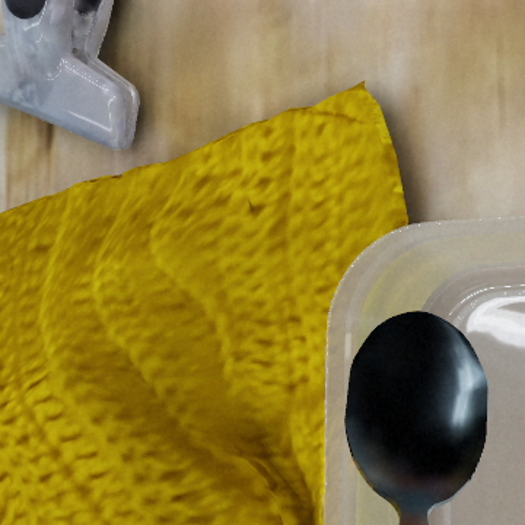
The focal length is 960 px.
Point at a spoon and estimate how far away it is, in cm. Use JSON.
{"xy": [406, 390], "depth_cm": 22.1}
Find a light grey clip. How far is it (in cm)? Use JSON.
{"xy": [64, 59], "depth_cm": 37.2}
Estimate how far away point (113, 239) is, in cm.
33.4
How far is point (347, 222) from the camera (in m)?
0.320
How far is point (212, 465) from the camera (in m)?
0.305
